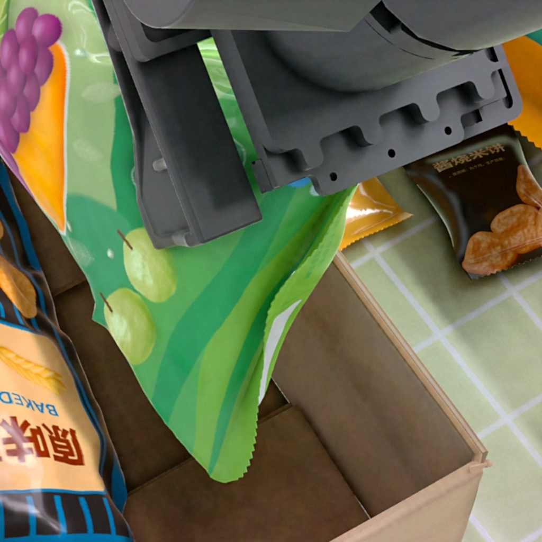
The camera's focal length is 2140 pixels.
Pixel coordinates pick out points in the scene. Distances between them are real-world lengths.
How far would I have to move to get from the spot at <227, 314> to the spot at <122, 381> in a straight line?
24.7 centimetres
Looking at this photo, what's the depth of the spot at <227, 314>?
65.2 centimetres
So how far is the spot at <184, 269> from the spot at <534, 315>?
30.7 centimetres
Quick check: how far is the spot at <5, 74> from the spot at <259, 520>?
24.8 centimetres
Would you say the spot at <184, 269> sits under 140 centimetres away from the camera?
yes
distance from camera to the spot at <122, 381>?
89.2 centimetres
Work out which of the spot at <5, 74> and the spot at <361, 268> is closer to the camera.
the spot at <5, 74>
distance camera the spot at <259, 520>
85.6 centimetres
